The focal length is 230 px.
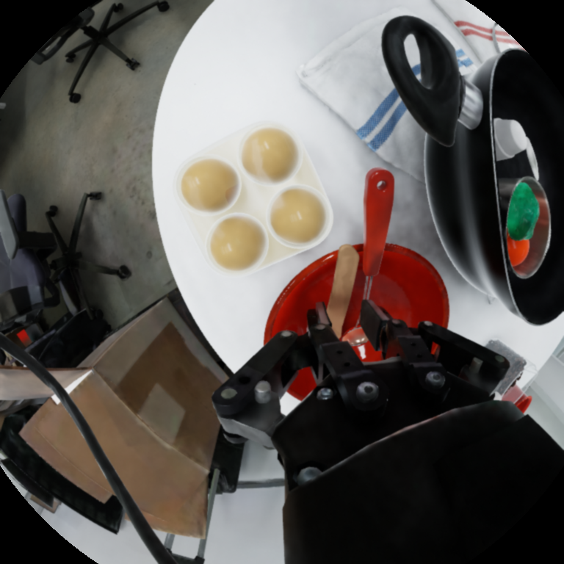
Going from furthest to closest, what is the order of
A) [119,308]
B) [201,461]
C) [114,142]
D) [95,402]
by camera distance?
[119,308], [114,142], [201,461], [95,402]

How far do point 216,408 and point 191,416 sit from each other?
1.197 feet

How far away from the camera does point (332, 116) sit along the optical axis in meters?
0.163

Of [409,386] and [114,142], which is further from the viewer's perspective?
[114,142]

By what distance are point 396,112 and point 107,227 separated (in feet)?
3.893

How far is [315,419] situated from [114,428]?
12.57 inches

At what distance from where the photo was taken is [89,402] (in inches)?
7.81

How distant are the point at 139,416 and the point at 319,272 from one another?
0.315 meters

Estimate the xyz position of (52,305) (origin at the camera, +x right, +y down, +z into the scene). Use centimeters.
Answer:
(-85.6, 8.9, 55.9)

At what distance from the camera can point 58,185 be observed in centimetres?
77.8

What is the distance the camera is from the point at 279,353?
0.328ft

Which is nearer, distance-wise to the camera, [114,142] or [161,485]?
[161,485]

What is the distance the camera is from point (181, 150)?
175 millimetres

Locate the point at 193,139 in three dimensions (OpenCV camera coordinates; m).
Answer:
(-0.080, -0.128, 0.172)

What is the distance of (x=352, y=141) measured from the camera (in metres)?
0.170

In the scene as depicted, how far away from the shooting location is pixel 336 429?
0.059 metres

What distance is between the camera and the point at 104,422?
8.02 inches
